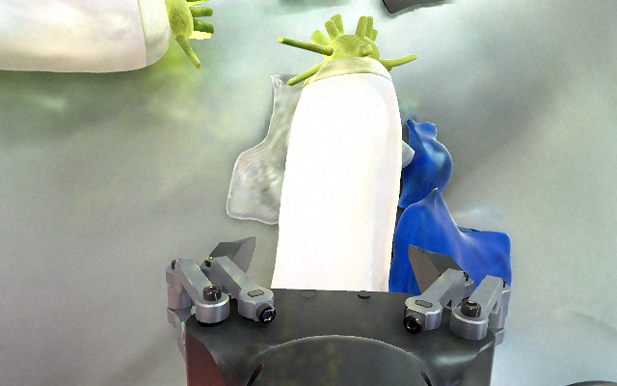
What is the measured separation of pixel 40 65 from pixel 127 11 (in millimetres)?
55

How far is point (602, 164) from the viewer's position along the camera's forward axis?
46.7cm

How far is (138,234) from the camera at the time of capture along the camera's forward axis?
234 mm

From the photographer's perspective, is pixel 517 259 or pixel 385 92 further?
pixel 517 259

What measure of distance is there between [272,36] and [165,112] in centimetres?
11.1

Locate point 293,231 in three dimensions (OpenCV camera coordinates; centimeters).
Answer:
(-0.9, 2.2, 22.2)

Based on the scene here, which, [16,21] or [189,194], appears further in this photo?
[189,194]

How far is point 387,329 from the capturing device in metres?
0.12

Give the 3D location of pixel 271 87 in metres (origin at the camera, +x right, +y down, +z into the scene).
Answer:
(-0.029, -0.082, 0.298)

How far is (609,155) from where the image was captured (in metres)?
0.48

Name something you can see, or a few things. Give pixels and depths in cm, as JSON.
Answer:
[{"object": "white radish", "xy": [365, 141], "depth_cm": 21.4}]

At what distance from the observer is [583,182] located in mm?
442

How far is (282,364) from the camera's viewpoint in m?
0.08

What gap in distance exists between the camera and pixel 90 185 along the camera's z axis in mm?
230

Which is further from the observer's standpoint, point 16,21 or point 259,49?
point 259,49

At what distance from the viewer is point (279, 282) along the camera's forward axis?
224 mm

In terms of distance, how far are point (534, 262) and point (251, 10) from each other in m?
0.35

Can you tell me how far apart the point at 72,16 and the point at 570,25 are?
58.3cm
